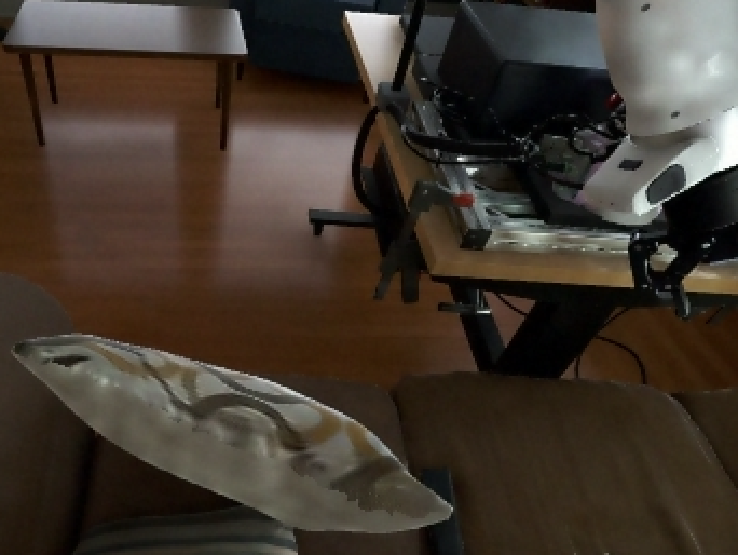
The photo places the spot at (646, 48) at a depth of 0.529 metres.
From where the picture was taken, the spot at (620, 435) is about 1.090 metres away.
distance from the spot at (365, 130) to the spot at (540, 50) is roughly 0.382 metres
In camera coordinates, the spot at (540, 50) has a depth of 1.178 metres.
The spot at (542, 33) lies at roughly 1.258 metres from the camera.
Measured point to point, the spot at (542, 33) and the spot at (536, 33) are 0.014 metres apart.
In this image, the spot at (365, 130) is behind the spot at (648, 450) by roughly 0.326 metres.
